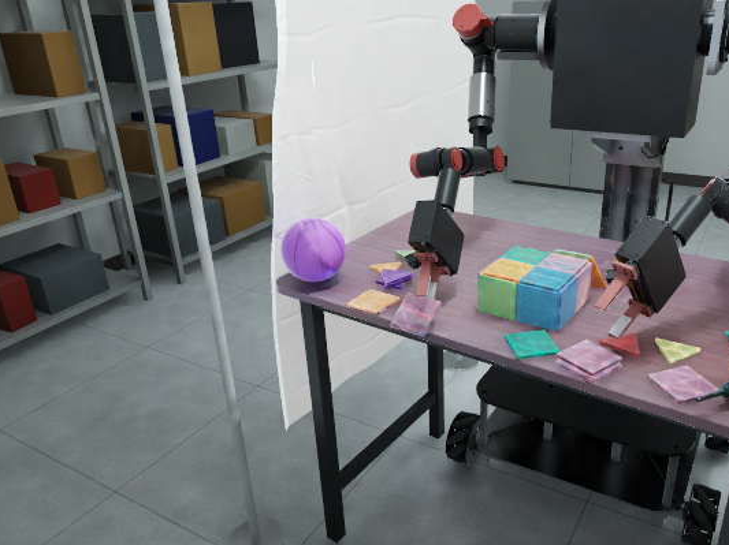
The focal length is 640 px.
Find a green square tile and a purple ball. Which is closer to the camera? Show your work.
Green square tile: at (524, 348), depth ≈ 106.4 cm
Purple ball: at (305, 256), depth ≈ 127.0 cm
Comparison: 106.4 < 127.0
Closer: green square tile
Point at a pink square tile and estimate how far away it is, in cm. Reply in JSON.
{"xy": [409, 314], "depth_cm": 116.6}
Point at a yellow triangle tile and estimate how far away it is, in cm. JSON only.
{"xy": [672, 348], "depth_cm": 105.0}
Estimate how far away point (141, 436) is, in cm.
206.8
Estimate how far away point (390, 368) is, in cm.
239.1
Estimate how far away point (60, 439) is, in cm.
206.8
